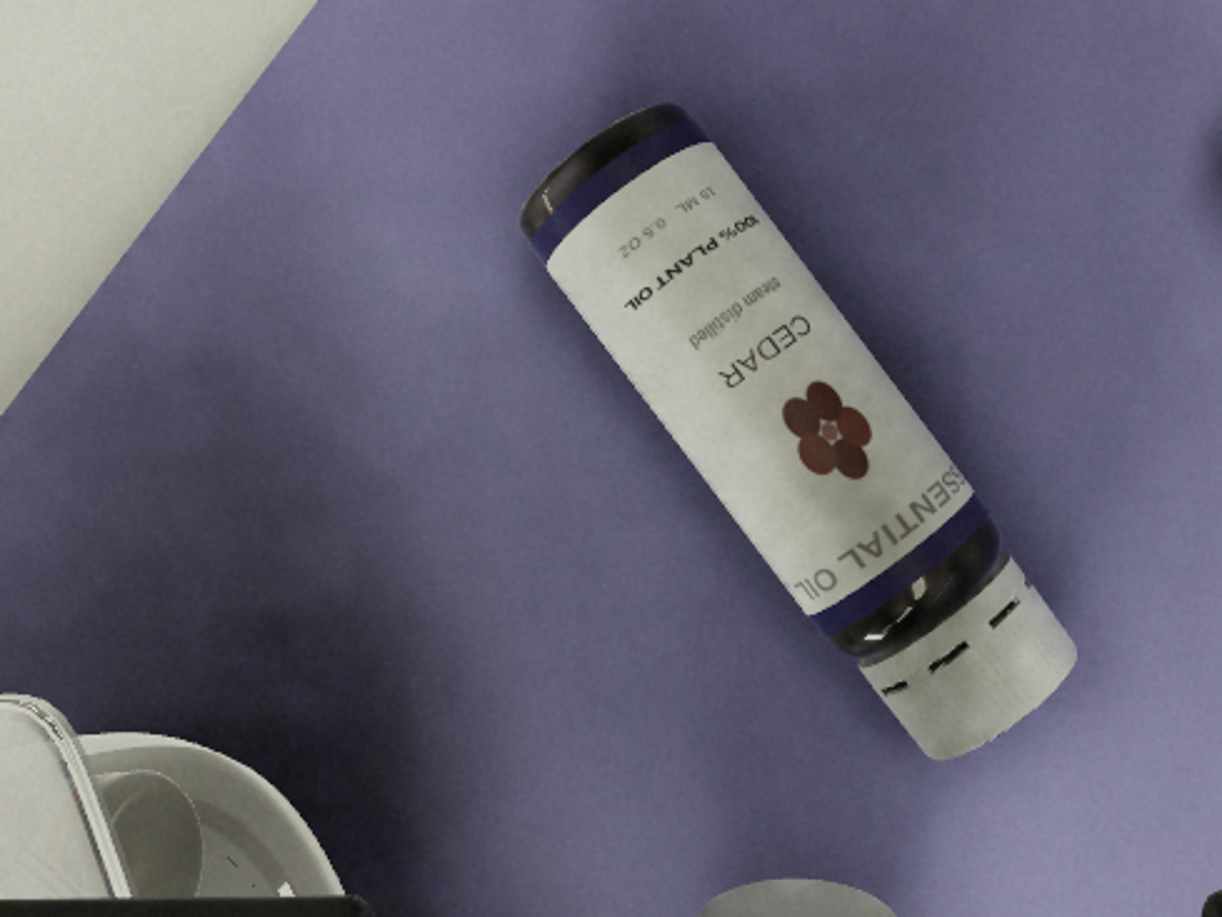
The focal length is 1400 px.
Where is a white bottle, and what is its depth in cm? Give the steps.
Location: (658, 231)
Opposite edges: (584, 145), (940, 619)
Size in pixels = sqrt((940 - 584)**2 + (619 - 145)**2) = 593 px
Real size ~ 6.3 cm
Depth = focal length * real size / size in pixels = 1400 * 6.3 / 593 = 14.9 cm
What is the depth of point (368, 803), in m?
0.196
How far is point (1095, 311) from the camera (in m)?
0.163
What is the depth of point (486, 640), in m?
0.187
